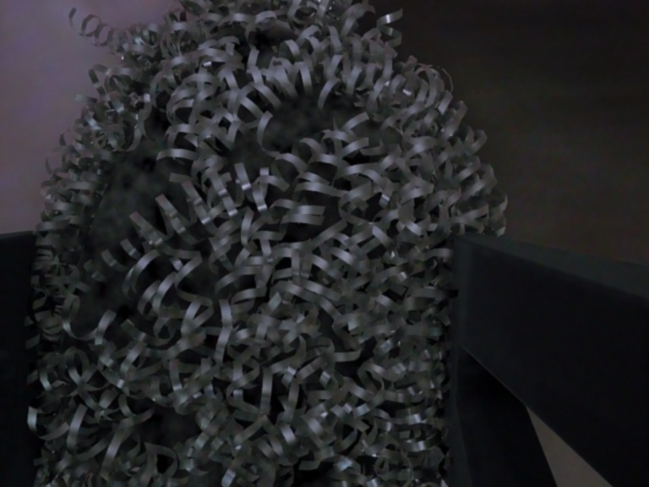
(1) From where this photo was taken, how far away is pixel (136, 366)?
Solution: 68 mm
(2) For the log: distance between pixel (160, 289) and pixel (531, 486)?
Solution: 37 mm
(3) Please report the distance between the lens and pixel (160, 289).
Solution: 65 mm
(4) What depth would a depth sensor at the camera report for pixel (160, 219)?
Solution: 70 mm
(5) Tell me how far into the scene pixel (289, 192) sits, measured from the camera.
Solution: 69 mm
(6) Quick one: depth of pixel (531, 486)?
Solution: 61 mm
(7) Range to pixel (71, 314)?
Solution: 71 mm
